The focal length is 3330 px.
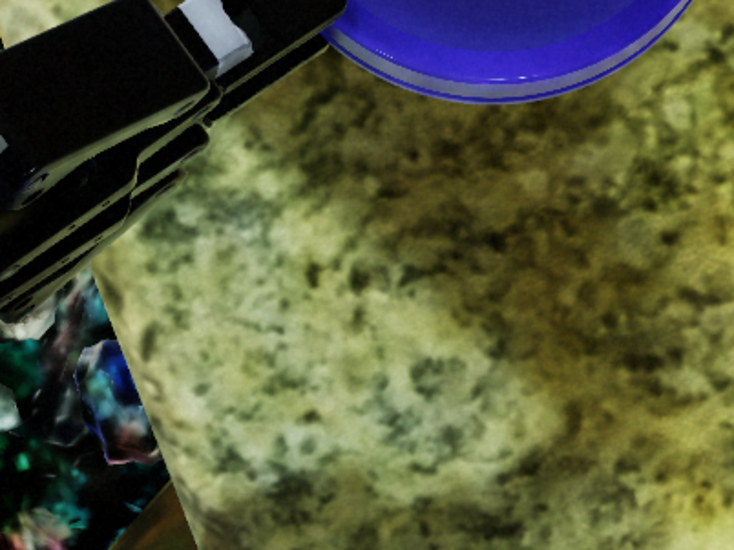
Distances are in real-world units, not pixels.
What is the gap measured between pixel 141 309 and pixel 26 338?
2.489 ft

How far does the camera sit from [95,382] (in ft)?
5.295

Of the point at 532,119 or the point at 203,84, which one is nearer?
the point at 203,84

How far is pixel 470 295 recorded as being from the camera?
2.945 ft

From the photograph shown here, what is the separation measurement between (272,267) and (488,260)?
0.058 meters

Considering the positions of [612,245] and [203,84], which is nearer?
[203,84]

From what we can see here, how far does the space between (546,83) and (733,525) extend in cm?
17.5

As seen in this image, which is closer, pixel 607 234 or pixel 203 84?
pixel 203 84

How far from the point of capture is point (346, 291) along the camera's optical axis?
2.945ft

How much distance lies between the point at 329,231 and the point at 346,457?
2.41 inches

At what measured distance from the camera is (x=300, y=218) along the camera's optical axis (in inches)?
35.44

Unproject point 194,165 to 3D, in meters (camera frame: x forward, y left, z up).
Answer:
(0.902, 0.047, 0.030)

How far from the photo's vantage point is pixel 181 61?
2.371ft

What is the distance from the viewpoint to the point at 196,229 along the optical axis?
899mm

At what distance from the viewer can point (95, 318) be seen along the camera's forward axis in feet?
5.437

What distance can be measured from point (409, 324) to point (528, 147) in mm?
58

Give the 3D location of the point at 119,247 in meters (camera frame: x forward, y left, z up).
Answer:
(0.900, 0.067, 0.007)

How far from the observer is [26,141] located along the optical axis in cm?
68.9

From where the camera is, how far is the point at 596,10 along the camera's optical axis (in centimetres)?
76.3

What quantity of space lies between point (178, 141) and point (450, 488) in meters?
0.162

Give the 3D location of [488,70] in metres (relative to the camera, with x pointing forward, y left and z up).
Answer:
(0.761, -0.028, 0.047)
